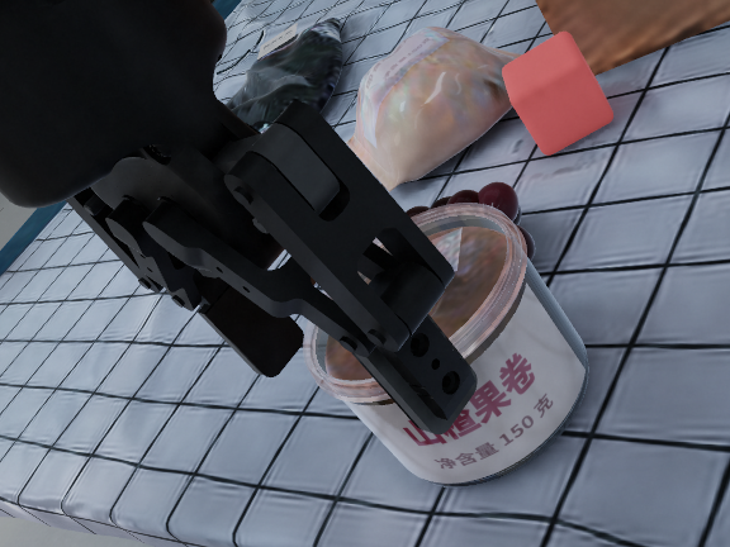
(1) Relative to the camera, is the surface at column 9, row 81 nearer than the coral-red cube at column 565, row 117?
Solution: yep
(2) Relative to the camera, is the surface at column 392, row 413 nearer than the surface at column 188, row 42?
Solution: nope
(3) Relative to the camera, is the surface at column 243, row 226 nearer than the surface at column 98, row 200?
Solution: yep
